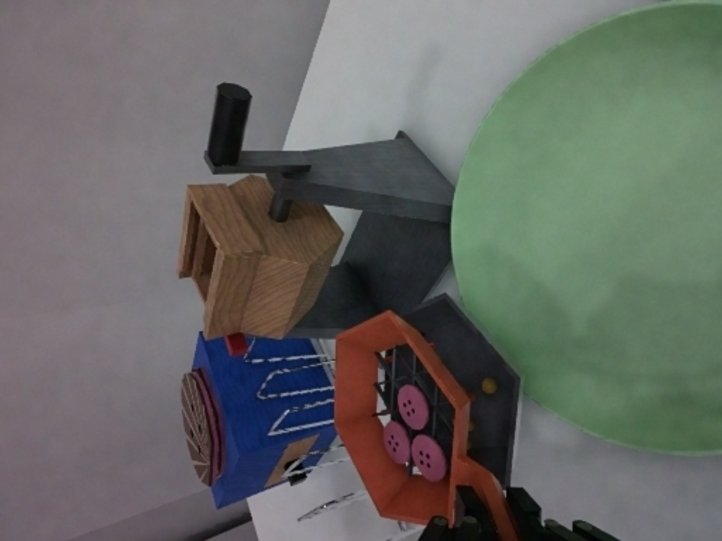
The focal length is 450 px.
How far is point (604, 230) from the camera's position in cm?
22.9

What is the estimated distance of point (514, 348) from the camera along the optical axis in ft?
0.878

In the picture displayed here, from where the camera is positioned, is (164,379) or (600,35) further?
(164,379)

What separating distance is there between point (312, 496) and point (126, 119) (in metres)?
0.474

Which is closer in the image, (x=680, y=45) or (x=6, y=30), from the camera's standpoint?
(x=680, y=45)

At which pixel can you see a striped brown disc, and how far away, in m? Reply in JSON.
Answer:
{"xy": [193, 405], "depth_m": 0.465}

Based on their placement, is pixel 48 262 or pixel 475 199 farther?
pixel 48 262

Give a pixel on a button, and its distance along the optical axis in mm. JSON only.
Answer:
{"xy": [406, 396], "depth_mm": 238}

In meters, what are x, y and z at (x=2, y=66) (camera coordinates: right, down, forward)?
(-0.279, -0.158, 0.351)

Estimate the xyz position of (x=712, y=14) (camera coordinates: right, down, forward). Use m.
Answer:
(0.132, -0.096, 0.169)

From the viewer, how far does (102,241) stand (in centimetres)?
52.9

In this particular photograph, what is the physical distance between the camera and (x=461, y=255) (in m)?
0.285

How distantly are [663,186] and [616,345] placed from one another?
0.081 metres

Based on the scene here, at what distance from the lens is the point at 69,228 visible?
495 millimetres

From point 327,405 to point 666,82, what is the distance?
0.387 meters

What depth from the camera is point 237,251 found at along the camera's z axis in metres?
0.241

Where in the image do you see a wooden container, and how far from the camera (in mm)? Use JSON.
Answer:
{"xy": [278, 285], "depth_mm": 268}

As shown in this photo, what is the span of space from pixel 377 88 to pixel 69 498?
1.272 m

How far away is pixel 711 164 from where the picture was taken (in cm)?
18.9

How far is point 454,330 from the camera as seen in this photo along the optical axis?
0.268 m

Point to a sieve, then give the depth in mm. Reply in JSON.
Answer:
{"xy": [356, 386], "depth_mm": 274}
